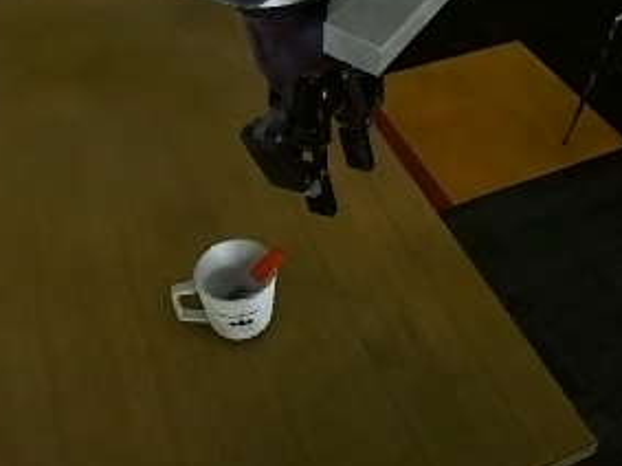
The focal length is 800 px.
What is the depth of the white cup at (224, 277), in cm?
93.5
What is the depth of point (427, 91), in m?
2.586
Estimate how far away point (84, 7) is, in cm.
151.4
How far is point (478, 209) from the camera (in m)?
2.183
